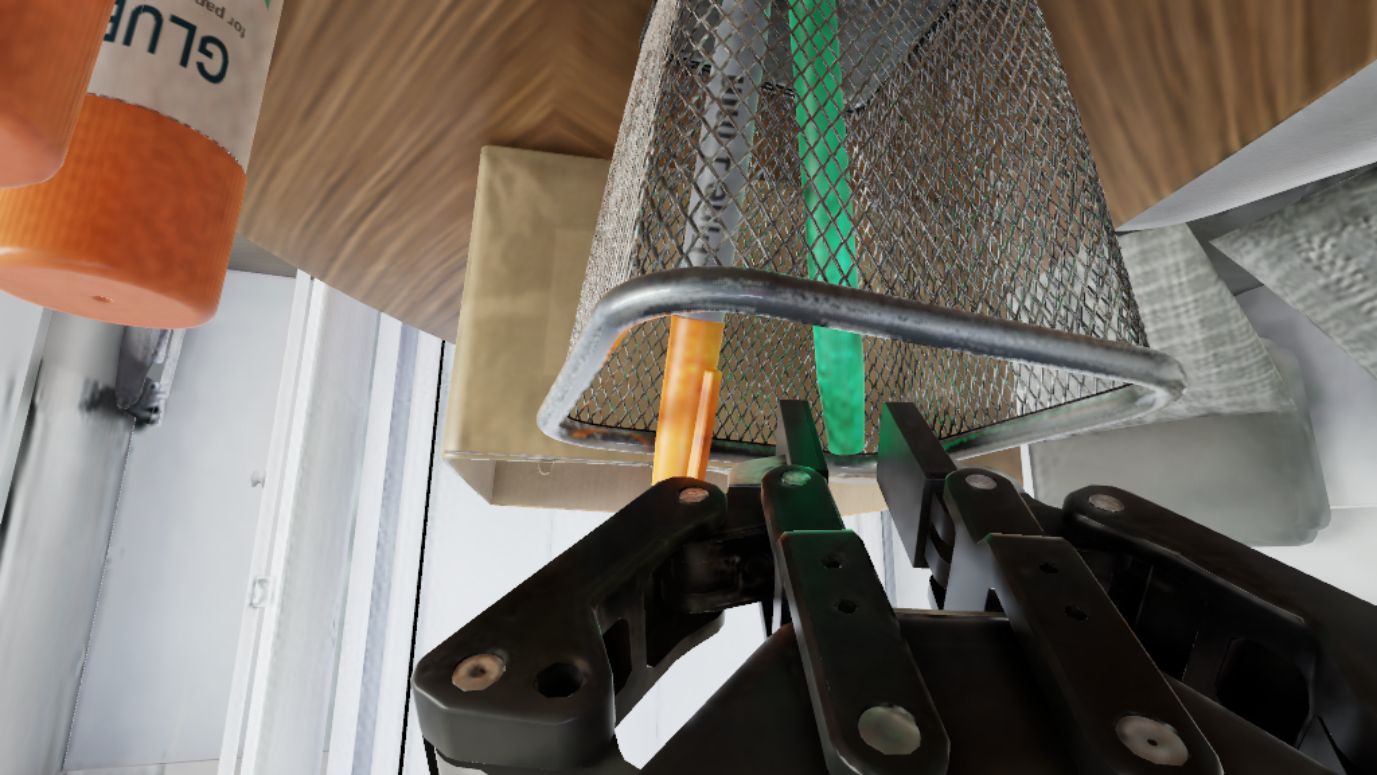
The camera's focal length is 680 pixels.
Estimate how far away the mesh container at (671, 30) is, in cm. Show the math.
Real size ~ 9.0 cm
Edges: (594, 237), (1117, 237)
Size in the image = 1117 - 594 = 523 px
Depth = focal length * real size / size in the image = 680 * 9.0 / 523 = 11.7 cm
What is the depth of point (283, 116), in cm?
22.5
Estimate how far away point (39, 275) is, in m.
0.090
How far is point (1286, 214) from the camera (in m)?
0.964
